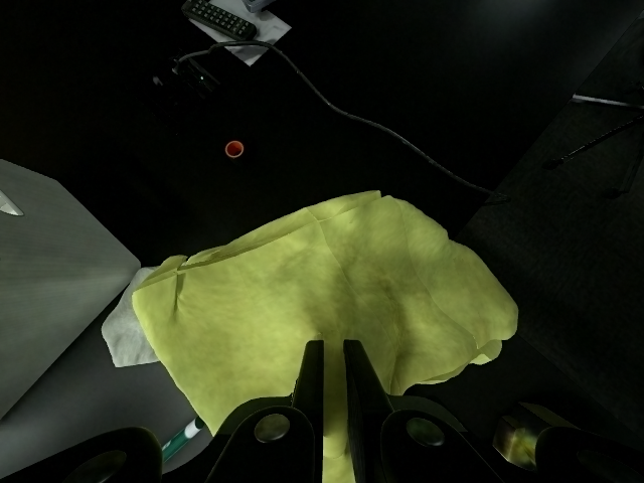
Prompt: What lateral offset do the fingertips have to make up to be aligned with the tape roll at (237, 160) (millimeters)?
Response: left: 160 millimetres

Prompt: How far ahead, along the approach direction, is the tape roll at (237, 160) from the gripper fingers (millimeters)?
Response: 255 millimetres

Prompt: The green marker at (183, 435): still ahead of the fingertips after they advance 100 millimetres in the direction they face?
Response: yes

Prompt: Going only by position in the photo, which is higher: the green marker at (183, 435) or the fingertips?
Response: the fingertips

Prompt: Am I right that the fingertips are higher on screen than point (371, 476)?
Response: yes

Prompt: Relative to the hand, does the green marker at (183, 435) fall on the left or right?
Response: left

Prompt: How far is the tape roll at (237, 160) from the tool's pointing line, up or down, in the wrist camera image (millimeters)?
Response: up: 235 millimetres

